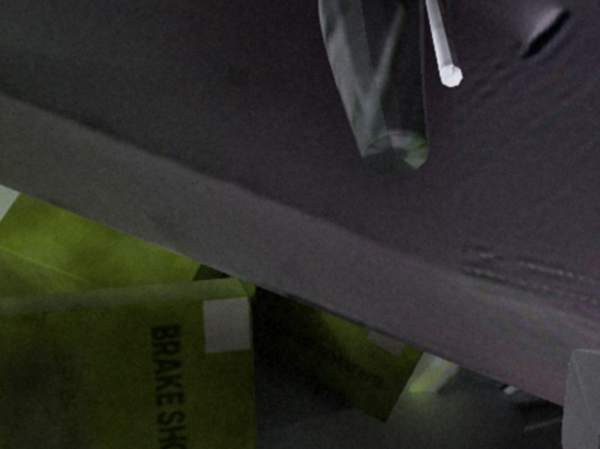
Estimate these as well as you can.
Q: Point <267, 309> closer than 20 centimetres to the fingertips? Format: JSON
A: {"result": false}
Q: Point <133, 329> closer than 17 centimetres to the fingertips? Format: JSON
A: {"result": false}
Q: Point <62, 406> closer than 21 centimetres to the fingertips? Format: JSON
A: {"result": false}
